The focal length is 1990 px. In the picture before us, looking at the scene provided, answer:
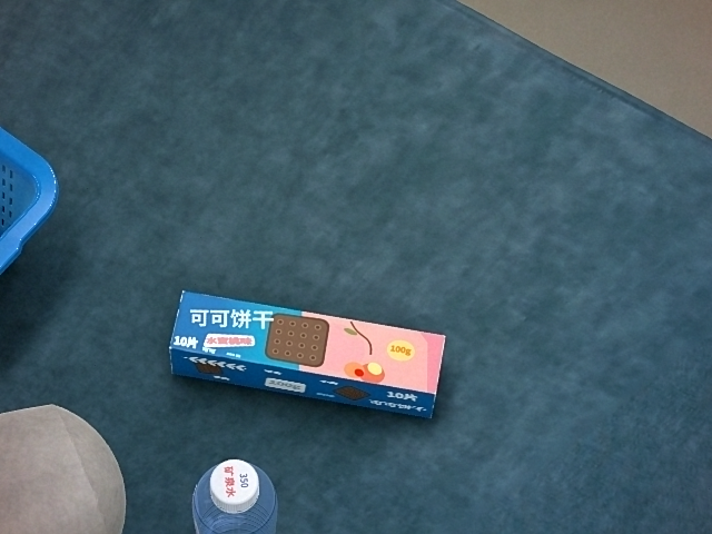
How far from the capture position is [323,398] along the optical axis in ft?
5.074

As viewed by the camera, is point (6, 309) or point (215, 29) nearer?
point (6, 309)

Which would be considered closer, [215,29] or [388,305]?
[388,305]

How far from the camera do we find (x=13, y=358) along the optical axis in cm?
155.4

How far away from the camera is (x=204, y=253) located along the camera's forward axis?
1603mm

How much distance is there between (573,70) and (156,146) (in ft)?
1.185

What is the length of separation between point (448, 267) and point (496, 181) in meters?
0.090

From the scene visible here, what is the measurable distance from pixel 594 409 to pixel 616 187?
0.663ft

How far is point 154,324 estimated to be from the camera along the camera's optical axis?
157.3cm

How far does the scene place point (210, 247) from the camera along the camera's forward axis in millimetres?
1606

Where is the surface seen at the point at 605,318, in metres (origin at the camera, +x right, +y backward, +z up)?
(0.200, -1.591, -0.041)

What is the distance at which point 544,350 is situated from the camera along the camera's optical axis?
62.06 inches

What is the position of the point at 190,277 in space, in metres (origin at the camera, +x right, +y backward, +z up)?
(-0.132, -1.593, -0.008)

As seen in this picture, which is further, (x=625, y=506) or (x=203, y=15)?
(x=203, y=15)

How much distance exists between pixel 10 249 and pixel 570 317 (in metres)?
0.446

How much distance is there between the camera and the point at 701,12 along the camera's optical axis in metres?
2.627

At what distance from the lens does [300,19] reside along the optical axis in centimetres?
170.9

